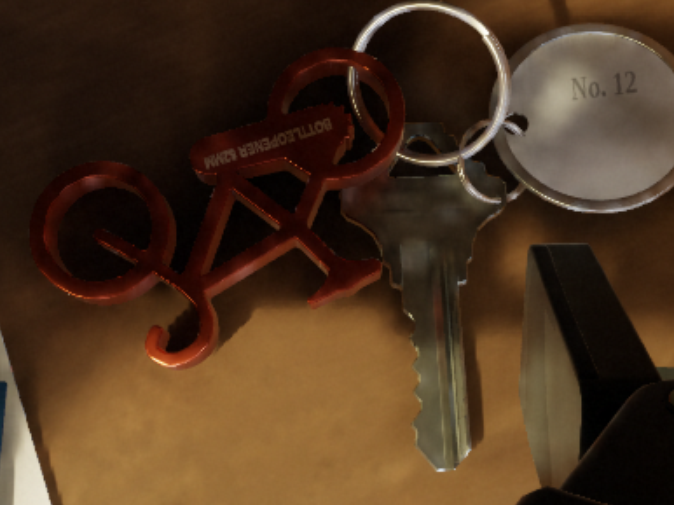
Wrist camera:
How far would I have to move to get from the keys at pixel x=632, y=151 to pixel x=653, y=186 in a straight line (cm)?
0.6 centimeters.
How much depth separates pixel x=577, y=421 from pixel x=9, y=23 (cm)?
7.2 centimeters.
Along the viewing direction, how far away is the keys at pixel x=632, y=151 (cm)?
16.6 centimeters.
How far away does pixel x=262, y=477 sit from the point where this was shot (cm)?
16.1 centimeters.
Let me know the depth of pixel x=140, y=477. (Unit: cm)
16.1 centimeters.
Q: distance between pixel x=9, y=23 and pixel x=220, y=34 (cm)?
3.3 centimeters.
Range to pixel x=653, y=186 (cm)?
16.3 centimeters.
